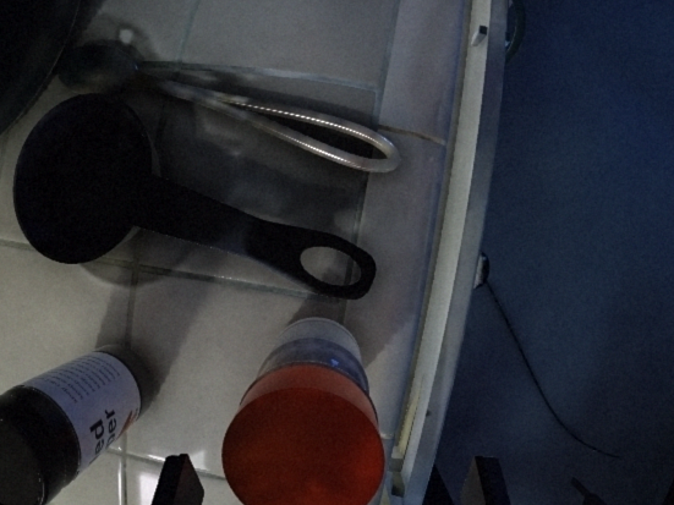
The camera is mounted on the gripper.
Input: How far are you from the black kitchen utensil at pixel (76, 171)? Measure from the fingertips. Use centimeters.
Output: 20.1cm
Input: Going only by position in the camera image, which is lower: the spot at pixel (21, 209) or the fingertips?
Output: the fingertips
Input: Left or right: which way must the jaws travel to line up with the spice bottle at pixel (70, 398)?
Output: left
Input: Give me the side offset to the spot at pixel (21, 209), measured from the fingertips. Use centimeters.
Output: left by 16.6cm
